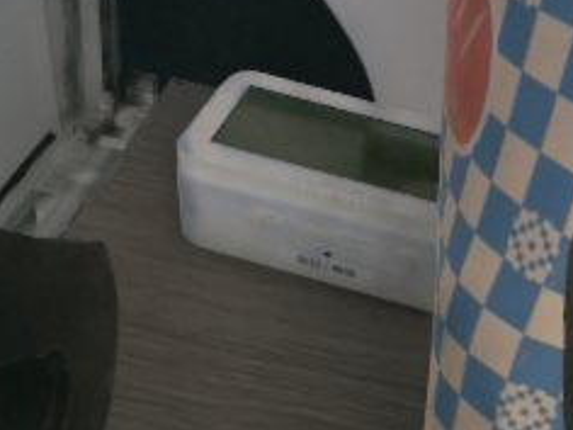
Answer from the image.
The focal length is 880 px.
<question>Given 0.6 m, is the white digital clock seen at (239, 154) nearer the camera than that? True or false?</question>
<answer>True</answer>
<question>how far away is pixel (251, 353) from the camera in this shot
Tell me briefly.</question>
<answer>About 0.327 m from the camera.</answer>
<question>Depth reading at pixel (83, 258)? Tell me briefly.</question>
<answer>Around 0.085 m.</answer>
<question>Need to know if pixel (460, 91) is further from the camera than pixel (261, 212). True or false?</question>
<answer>False</answer>
